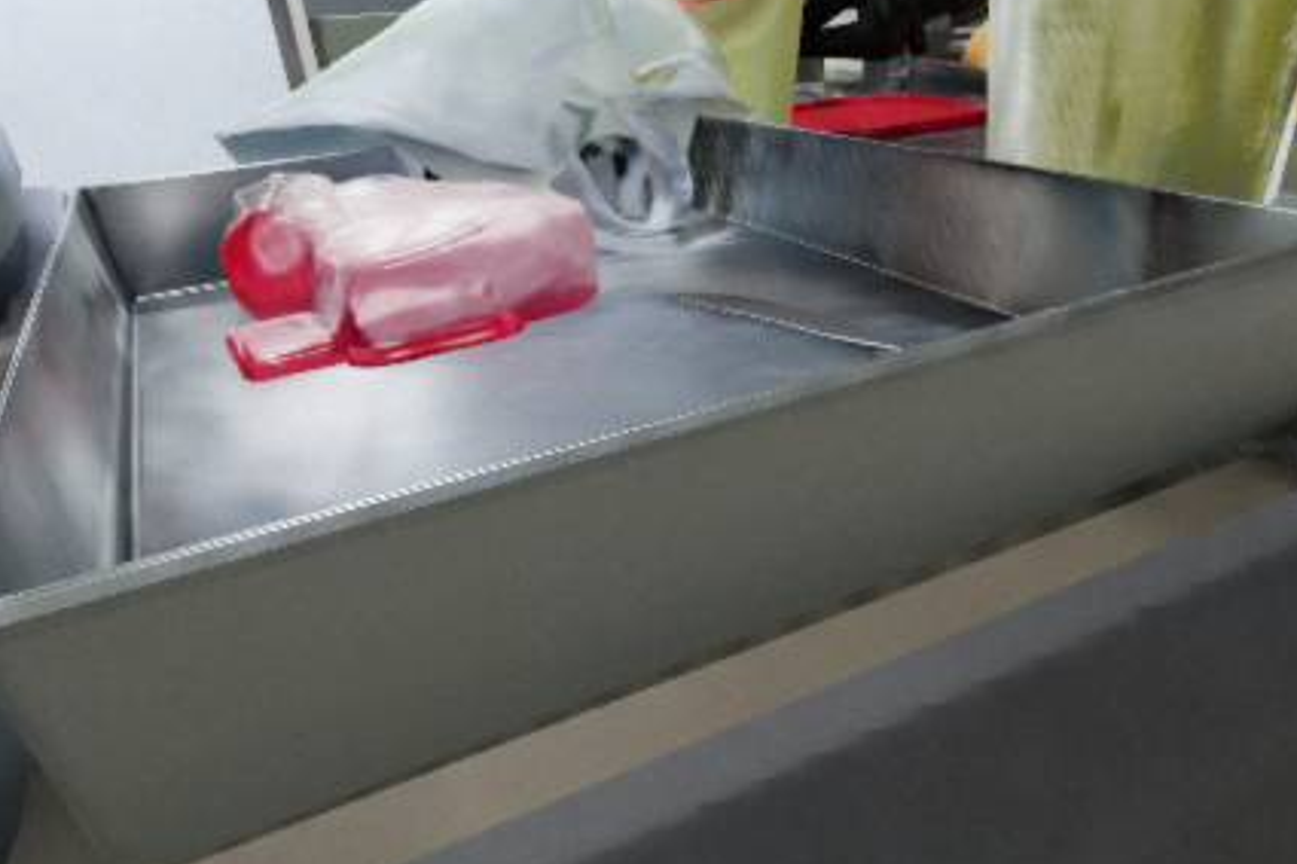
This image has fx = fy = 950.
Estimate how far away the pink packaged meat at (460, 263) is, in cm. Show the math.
Real span ≈ 14.6 cm
Edge pixels: (226, 280), (597, 254)
Apparent span = √((597 - 226)² + (280 - 254)²) = 372 px
Distance = focal length · real span / apparent span = 950 · 14.6 / 372 = 37.3 cm
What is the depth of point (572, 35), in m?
0.52
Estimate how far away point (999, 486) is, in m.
0.22
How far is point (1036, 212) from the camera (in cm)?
33.7
